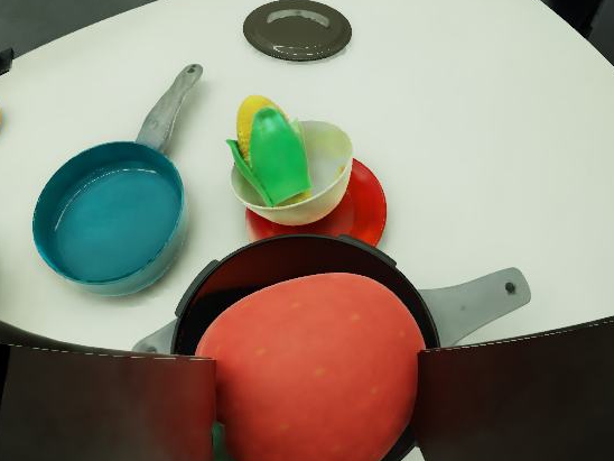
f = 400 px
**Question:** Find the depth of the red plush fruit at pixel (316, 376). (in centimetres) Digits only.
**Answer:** 6.2

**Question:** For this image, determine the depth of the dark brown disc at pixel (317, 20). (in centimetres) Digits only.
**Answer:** 35.8

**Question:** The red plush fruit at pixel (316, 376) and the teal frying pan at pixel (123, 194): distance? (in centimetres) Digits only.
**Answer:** 26.0

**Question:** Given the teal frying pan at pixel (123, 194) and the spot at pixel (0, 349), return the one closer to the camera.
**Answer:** spot at pixel (0, 349)

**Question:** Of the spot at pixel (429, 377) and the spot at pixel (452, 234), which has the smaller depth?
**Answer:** spot at pixel (429, 377)

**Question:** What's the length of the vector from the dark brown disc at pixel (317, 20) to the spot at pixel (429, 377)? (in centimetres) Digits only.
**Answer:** 37.3

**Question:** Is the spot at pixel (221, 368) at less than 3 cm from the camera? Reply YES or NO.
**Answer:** NO

